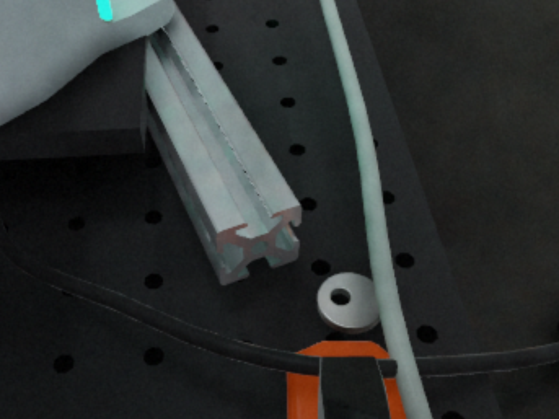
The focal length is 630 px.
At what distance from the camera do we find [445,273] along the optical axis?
0.19 m

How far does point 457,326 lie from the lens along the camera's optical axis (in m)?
0.18

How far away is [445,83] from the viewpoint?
0.27 m

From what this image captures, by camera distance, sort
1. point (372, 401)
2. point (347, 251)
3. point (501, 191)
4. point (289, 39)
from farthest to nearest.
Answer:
1. point (289, 39)
2. point (501, 191)
3. point (347, 251)
4. point (372, 401)

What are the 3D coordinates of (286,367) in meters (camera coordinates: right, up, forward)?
(0.001, -0.038, 0.152)

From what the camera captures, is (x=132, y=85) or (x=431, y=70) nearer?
(x=132, y=85)

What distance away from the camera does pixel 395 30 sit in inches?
11.55

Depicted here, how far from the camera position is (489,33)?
11.49 inches

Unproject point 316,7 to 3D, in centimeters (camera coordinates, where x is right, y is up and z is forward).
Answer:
(1.5, 8.7, 28.2)

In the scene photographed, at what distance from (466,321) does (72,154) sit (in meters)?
0.13

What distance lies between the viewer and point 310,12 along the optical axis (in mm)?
280

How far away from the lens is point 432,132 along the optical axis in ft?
0.82

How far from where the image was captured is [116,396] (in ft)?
0.54

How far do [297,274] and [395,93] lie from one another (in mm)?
108

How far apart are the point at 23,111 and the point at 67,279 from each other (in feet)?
0.18

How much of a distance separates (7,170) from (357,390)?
5.83 inches

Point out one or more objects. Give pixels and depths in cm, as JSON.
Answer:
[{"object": "round disc", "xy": [362, 295], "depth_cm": 18.2}]
